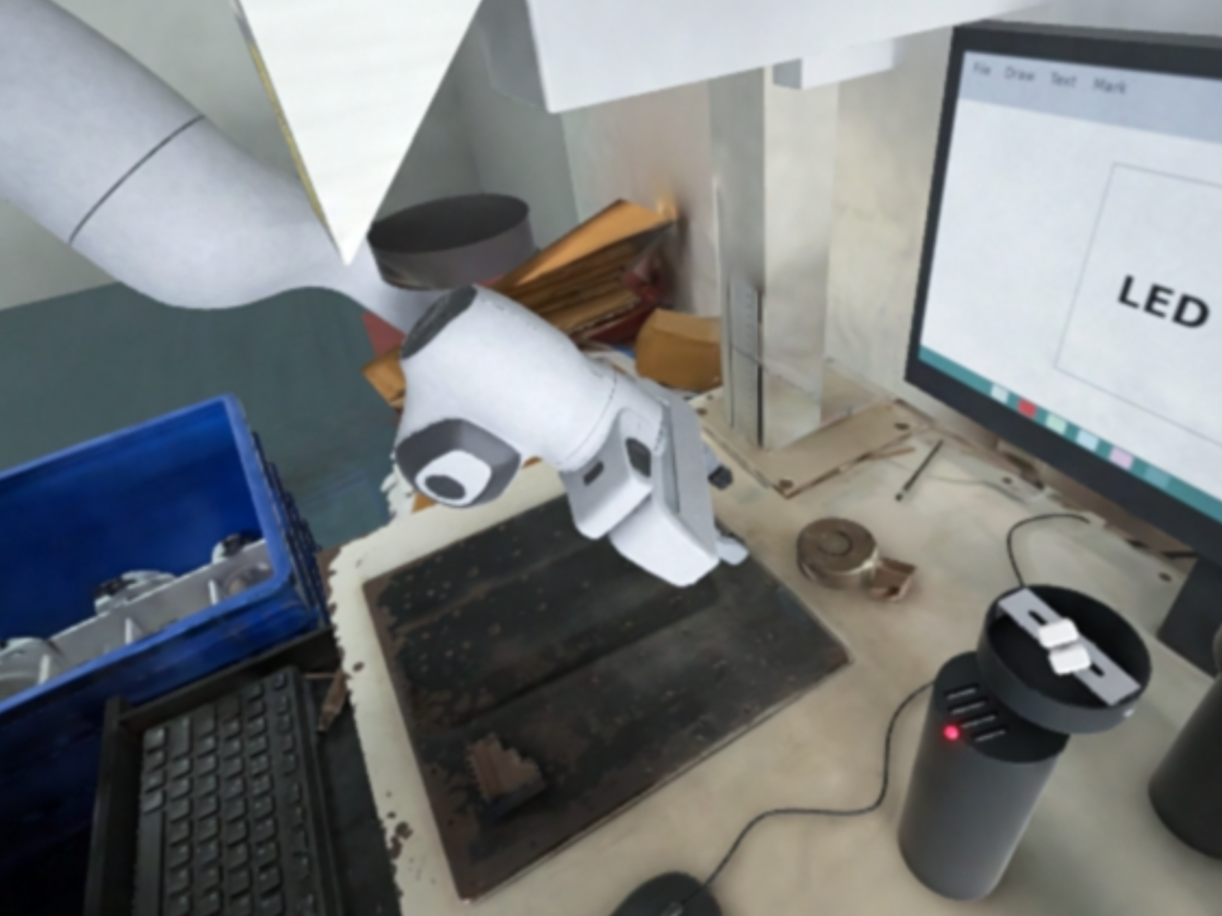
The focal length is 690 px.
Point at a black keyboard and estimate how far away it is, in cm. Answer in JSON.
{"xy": [233, 906], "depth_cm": 49.0}
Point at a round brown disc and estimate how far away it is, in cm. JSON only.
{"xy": [847, 541], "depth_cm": 61.1}
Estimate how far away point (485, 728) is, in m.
0.52
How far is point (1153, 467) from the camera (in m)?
0.45
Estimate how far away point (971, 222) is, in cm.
50.7
